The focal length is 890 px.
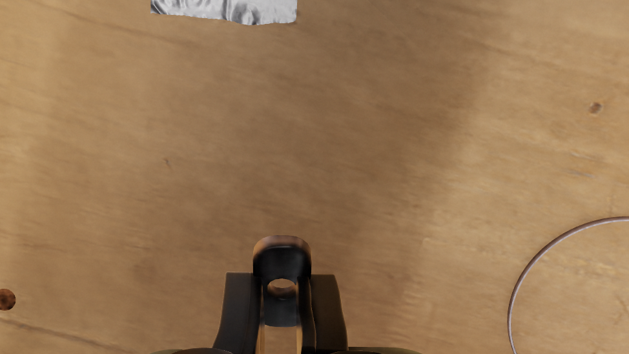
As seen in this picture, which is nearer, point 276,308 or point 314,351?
point 314,351

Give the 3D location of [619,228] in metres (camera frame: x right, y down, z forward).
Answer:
(0.110, 0.019, 0.324)

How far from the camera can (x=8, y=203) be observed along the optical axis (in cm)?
31.5

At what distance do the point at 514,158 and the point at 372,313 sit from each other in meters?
0.078

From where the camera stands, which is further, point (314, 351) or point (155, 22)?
point (155, 22)

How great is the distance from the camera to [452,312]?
1.098 ft

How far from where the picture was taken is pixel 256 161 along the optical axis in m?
0.312

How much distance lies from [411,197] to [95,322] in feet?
0.417

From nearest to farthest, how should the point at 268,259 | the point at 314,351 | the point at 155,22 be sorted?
the point at 314,351 → the point at 268,259 → the point at 155,22

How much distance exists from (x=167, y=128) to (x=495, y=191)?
0.118 meters

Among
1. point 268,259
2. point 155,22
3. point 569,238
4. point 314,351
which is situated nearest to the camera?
point 314,351

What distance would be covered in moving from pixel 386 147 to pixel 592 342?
112mm

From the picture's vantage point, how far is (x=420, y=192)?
0.318 m

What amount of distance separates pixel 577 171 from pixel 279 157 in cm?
10.5

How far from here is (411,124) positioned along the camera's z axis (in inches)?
12.16

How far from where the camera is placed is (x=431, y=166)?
314 millimetres

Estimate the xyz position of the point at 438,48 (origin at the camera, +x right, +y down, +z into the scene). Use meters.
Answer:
(0.042, -0.043, 0.300)

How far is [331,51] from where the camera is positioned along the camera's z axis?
0.299m

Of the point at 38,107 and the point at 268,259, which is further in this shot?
the point at 38,107

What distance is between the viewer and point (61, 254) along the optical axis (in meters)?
0.323

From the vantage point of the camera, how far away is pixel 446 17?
29.6 cm

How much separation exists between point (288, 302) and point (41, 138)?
0.582 ft

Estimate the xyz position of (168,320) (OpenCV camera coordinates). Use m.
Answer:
(-0.055, 0.054, 0.333)
